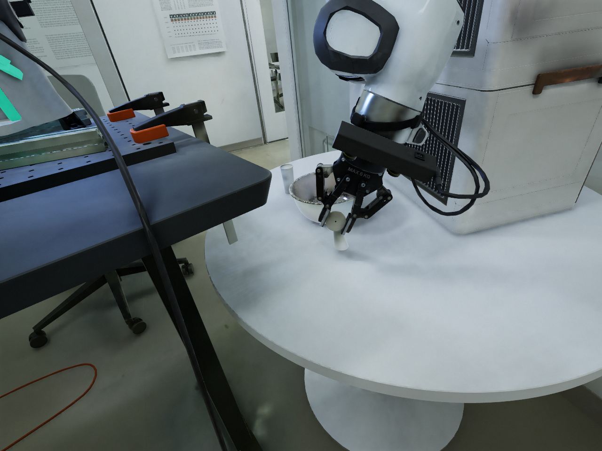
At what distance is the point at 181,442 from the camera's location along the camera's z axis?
98.7 centimetres

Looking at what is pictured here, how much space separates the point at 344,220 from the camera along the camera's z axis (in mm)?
518

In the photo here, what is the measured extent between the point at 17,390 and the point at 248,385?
3.140ft

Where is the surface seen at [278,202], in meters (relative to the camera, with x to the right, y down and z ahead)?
(-0.061, -0.063, 0.806)

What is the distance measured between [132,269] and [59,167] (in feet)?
4.828

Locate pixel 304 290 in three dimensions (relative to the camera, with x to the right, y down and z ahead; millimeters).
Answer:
(6, 112, 515)

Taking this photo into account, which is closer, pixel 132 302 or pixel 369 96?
pixel 369 96

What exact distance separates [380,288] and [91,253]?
0.417m

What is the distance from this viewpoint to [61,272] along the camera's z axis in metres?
0.192

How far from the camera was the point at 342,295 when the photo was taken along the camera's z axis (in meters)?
0.495

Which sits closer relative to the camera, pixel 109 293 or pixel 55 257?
pixel 55 257

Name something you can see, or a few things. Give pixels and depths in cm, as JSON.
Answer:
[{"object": "office chair", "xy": [40, 340], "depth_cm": 137.2}, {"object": "small white cup", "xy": [288, 170], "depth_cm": 79.9}]

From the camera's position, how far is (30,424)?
108.6 cm

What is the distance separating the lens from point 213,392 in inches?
28.39

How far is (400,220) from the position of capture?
2.197ft

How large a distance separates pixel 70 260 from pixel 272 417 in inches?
41.41

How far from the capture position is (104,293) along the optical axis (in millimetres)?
1656

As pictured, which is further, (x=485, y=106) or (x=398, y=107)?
(x=485, y=106)
